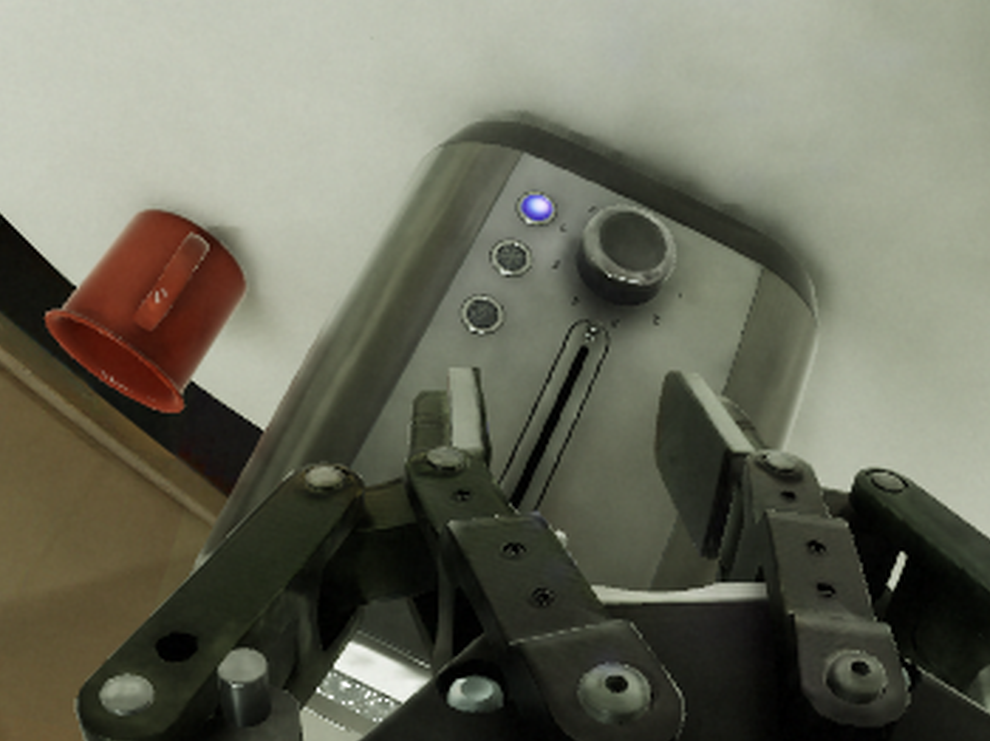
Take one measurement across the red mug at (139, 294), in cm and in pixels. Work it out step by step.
Actual size ≈ 7.8 cm
Edge pixels: (97, 260), (208, 349)
Size in the image = √((208 - 97)² + (349 - 260)²) = 142 px
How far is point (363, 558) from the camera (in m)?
0.12
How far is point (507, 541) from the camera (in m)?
0.10
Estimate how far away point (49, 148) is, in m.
0.43
